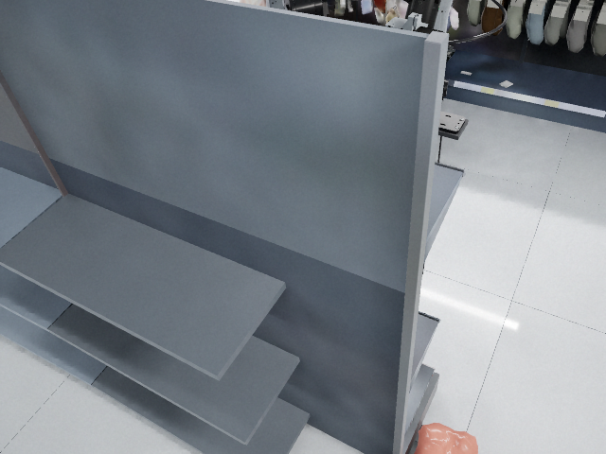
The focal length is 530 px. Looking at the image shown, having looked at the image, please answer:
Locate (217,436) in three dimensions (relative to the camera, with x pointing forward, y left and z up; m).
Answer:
(1.972, 0.317, -0.775)

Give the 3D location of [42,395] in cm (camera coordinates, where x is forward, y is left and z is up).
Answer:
(229.7, 112.3, -72.8)

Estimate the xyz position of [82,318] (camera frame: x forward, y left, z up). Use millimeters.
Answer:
(1893, 781, -324)

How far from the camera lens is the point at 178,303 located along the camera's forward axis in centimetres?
141.0

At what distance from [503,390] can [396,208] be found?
1482 millimetres

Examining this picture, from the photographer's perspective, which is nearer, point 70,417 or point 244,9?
point 244,9

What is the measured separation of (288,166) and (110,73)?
1.538 feet

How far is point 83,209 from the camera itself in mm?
1705

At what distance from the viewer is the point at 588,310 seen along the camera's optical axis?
7.821 ft

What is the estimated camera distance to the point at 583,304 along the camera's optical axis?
7.904ft

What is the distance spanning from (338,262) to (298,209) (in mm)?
163

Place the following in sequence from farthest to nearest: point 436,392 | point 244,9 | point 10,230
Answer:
point 436,392 → point 10,230 → point 244,9

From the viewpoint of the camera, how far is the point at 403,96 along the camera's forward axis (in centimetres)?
83.8

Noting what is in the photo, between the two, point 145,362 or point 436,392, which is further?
point 436,392

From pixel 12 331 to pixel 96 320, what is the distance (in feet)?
2.51

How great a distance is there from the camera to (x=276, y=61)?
3.023 ft

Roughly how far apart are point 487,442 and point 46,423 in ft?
5.80

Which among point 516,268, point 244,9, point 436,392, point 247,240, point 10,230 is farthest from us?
point 516,268

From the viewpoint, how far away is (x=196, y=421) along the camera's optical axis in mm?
2020

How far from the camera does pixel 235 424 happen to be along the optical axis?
1571mm

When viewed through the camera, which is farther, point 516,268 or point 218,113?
point 516,268

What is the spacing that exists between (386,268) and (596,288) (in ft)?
5.78

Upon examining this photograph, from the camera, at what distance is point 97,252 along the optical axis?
61.75 inches
